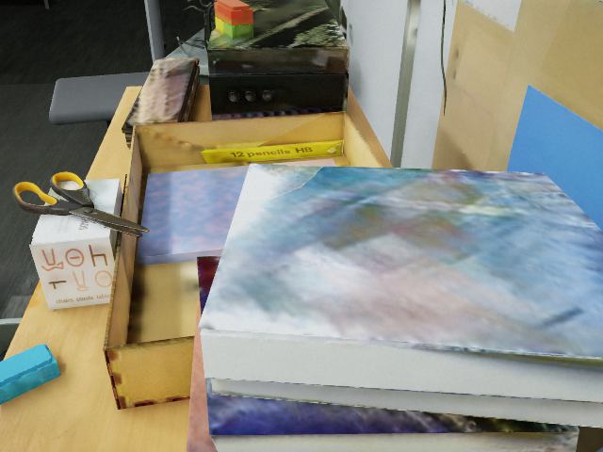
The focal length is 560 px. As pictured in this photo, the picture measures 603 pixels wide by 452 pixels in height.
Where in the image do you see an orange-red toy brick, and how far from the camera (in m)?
(239, 9), 0.959 m

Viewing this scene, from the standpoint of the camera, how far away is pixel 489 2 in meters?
1.288

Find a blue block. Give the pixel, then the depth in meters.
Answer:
[39, 372], 0.537 meters

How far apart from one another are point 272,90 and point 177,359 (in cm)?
59.3

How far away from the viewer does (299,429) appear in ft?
0.962

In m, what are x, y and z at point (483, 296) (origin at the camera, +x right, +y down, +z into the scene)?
(0.092, 0.035, 0.282)

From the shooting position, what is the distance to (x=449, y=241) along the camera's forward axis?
0.322 meters

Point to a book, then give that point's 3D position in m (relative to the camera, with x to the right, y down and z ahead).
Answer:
(334, 304), at (0.016, 0.039, 0.275)

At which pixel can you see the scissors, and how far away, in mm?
(105, 219), 618 mm

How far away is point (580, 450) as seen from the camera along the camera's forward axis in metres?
0.912

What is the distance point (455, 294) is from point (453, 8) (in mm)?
1402

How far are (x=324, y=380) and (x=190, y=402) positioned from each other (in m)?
0.114

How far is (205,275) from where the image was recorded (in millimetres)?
400

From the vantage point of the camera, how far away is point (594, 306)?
277 millimetres

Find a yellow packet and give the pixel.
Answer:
(328,146)

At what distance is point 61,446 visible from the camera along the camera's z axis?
0.488 m

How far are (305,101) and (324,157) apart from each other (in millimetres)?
109

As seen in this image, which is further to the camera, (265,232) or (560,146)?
(560,146)

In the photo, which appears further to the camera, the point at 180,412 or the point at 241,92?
the point at 241,92

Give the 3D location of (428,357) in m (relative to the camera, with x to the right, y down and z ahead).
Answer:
(0.058, 0.061, 0.259)

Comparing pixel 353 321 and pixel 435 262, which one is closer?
pixel 353 321

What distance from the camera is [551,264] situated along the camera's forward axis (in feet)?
0.994
